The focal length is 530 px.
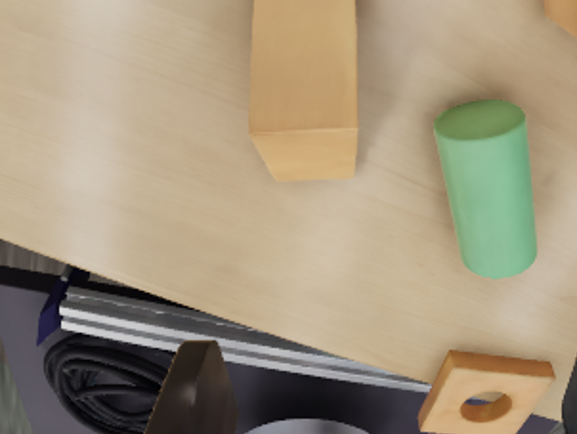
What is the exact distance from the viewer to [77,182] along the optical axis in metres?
0.26

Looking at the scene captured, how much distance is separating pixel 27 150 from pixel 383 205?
183 mm

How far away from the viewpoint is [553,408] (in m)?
0.35

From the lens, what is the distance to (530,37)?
0.664 ft

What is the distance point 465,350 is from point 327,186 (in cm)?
14.7

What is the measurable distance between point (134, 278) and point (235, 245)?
0.07 meters

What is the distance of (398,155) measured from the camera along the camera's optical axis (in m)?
0.24

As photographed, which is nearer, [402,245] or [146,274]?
[402,245]

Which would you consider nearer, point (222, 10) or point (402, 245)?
point (222, 10)

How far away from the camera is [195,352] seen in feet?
0.28

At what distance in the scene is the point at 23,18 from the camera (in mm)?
213

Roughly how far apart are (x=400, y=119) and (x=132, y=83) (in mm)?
121

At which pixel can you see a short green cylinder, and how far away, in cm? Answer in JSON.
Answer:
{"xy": [465, 142], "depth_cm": 19.6}

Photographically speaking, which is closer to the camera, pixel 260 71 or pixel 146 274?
pixel 260 71

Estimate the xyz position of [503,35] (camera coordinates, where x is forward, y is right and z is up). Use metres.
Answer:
(0.204, 0.086, 0.080)

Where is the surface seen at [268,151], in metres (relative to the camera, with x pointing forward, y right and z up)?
(0.203, -0.008, 0.025)

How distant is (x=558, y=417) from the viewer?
35.3 centimetres

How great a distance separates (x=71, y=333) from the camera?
46.7 cm
